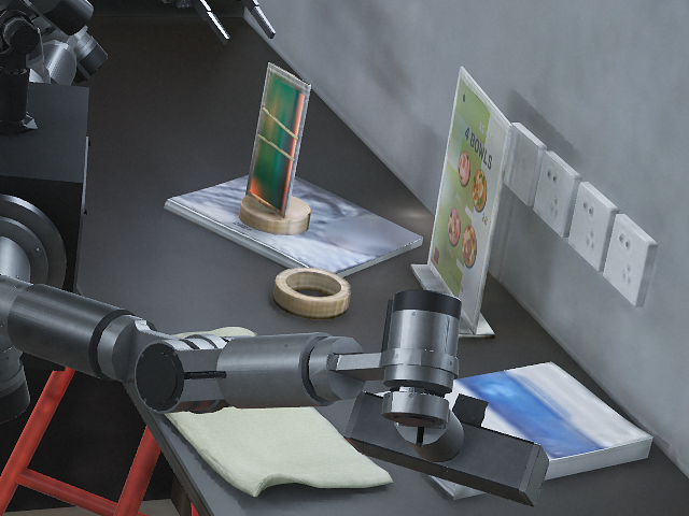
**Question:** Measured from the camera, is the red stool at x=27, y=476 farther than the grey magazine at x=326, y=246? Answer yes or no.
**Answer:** Yes

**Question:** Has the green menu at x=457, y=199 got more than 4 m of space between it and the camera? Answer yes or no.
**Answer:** No

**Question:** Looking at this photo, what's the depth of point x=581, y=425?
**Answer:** I'd say 2.62 m.

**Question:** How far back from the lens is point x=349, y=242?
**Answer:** It's 3.05 m away.

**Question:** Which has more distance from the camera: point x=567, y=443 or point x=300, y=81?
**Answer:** Point x=300, y=81 is the more distant one.

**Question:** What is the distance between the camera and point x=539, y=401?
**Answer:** I'd say 2.66 m.

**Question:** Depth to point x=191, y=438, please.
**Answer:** Estimated at 2.48 m.

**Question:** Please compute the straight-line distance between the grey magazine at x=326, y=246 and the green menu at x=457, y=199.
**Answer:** 0.22 m or so.

